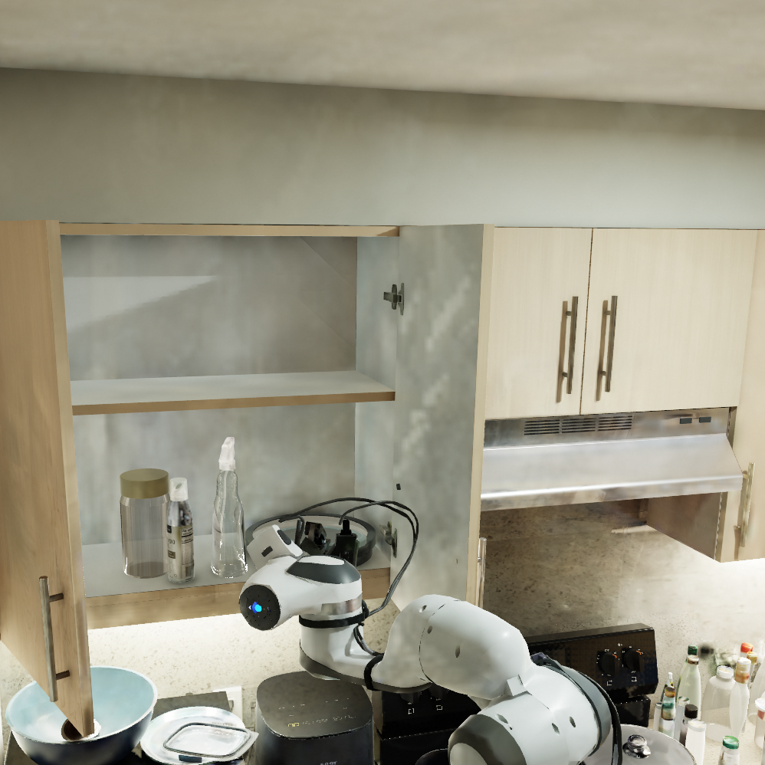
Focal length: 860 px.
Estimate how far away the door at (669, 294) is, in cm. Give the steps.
Real size ≈ 38.8 cm
Edge pixels: (662, 409), (674, 229)
Size in pixels = √((674 - 662)² + (409 - 229)²) = 180 px
Depth = focal length · real size / size in pixels = 860 · 38.8 / 180 = 185.4 cm
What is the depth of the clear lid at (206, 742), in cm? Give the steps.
Real size ≈ 18.9 cm
Edge pixels: (163, 740), (251, 745)
Size in pixels = √((251 - 163)² + (745 - 740)²) = 88 px
Depth = focal length · real size / size in pixels = 860 · 18.9 / 88 = 184.7 cm
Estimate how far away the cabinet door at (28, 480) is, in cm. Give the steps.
Real size ≈ 76.7 cm
Edge pixels: (10, 220), (43, 691)
Size in pixels = √((43 - 10)² + (691 - 220)²) = 472 px
Depth = focal length · real size / size in pixels = 860 · 76.7 / 472 = 139.8 cm
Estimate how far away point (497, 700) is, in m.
1.02
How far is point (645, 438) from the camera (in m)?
1.91
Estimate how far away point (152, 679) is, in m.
2.04
